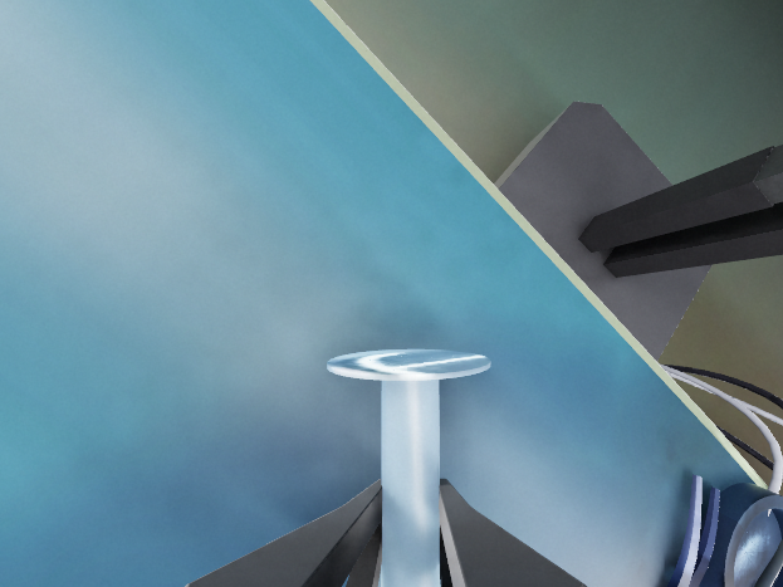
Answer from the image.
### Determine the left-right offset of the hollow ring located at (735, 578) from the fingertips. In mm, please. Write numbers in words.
one hundred eighty-three millimetres right

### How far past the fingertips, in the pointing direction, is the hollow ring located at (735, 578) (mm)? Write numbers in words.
sixty-four millimetres

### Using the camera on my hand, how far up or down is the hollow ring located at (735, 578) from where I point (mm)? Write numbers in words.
ninety-four millimetres down

